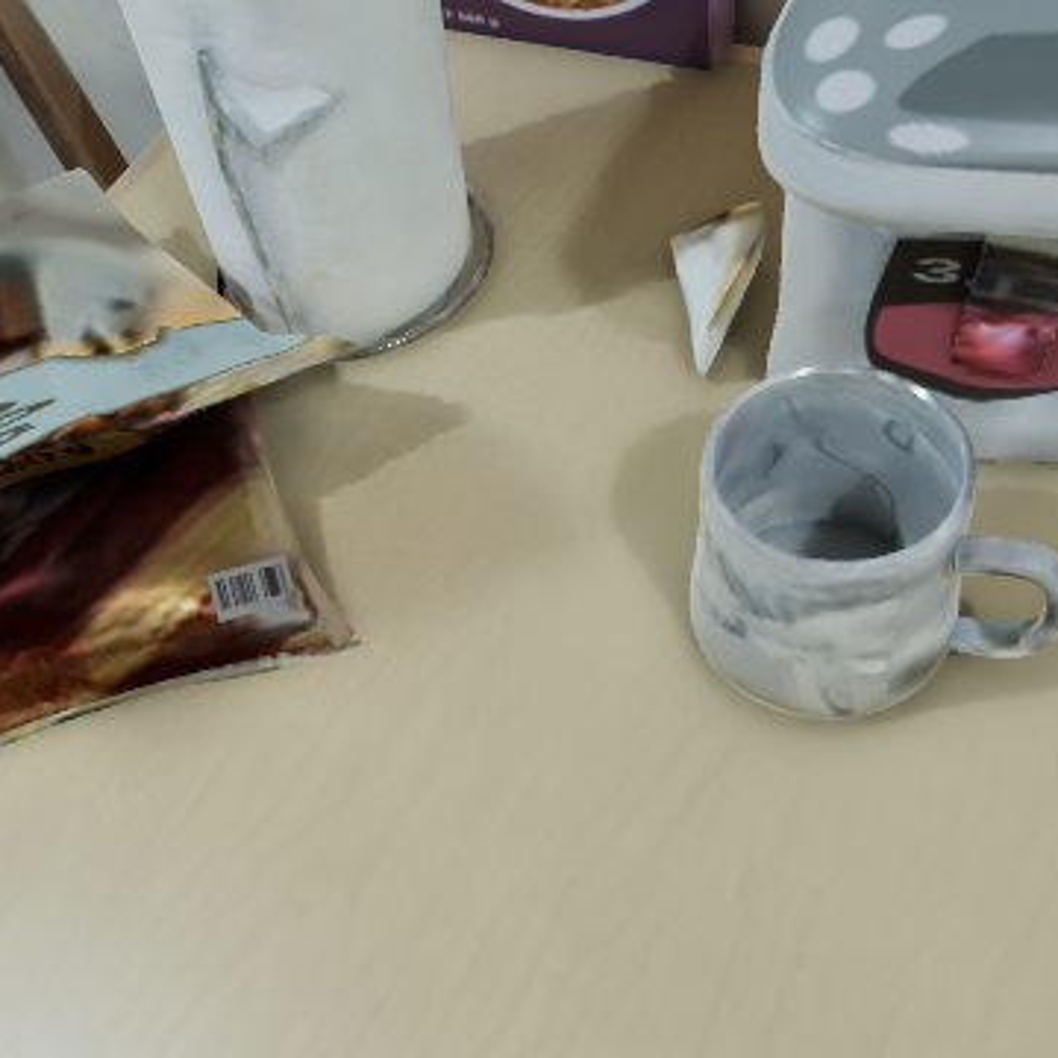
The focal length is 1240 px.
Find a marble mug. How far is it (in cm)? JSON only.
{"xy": [891, 501], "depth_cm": 52.2}
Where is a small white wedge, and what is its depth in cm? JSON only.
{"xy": [727, 274], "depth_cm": 59.8}
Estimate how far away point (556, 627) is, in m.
0.55
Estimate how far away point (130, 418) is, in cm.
56.5
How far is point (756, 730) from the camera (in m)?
0.51
